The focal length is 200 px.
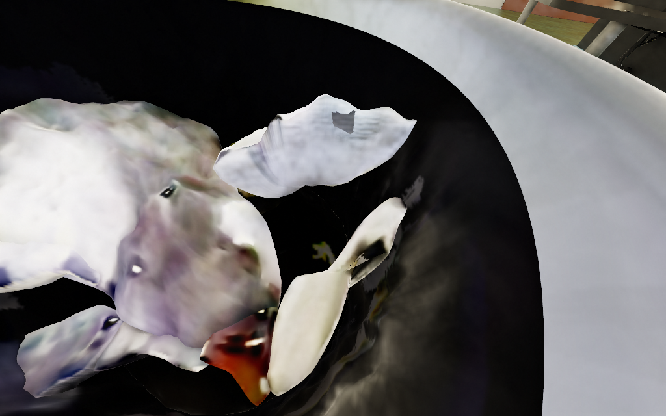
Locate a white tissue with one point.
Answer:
(322, 146)

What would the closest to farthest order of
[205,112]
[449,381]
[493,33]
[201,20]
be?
[449,381] < [493,33] < [201,20] < [205,112]

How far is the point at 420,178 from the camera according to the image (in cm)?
9.6

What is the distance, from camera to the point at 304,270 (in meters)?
0.18

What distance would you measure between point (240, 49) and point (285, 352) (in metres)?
0.20

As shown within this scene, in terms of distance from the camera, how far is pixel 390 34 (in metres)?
0.10

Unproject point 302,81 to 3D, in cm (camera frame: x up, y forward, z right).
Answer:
(9.9, 15.6, -2.4)

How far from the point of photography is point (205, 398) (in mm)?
138

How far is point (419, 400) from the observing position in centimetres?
4.1

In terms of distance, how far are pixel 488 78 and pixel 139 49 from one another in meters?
0.21

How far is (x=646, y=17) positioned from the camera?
0.824 feet

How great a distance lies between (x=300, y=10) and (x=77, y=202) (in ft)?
0.56

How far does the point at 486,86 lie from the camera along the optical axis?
62 mm

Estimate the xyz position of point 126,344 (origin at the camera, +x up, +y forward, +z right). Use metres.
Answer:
(-0.074, 0.108, -0.112)

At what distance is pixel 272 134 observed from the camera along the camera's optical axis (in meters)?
0.09

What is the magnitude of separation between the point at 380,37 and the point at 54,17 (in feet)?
0.60

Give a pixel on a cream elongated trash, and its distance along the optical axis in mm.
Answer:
[317, 324], 91 mm

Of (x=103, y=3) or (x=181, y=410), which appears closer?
(x=103, y=3)

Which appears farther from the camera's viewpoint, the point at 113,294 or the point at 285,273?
the point at 285,273
